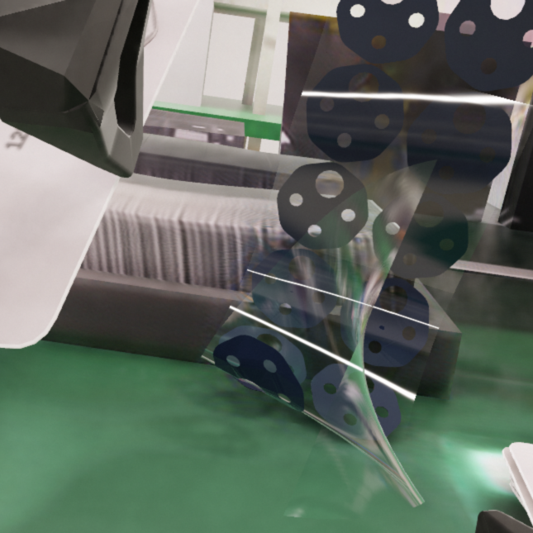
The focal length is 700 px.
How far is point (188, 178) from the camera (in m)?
0.630
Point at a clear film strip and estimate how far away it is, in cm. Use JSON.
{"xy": [357, 212], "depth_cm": 25.1}
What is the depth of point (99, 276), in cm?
42.5
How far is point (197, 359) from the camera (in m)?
0.429
